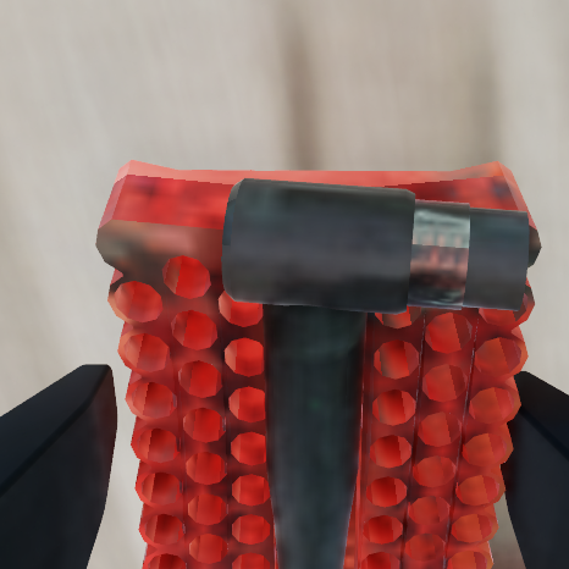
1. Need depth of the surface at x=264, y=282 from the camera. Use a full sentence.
The z-distance from the camera to the surface at x=264, y=282 is 103 mm.
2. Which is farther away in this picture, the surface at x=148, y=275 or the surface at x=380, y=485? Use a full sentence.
Depth comparison of the surface at x=148, y=275 and the surface at x=380, y=485: the farther is the surface at x=380, y=485.
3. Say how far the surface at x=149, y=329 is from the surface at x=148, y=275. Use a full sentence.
From the surface at x=149, y=329 to the surface at x=148, y=275 it is 7 mm.
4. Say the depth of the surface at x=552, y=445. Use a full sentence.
Looking through the camera, the surface at x=552, y=445 is about 113 mm away.
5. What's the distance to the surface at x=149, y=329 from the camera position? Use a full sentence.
The surface at x=149, y=329 has a depth from the camera of 120 mm.
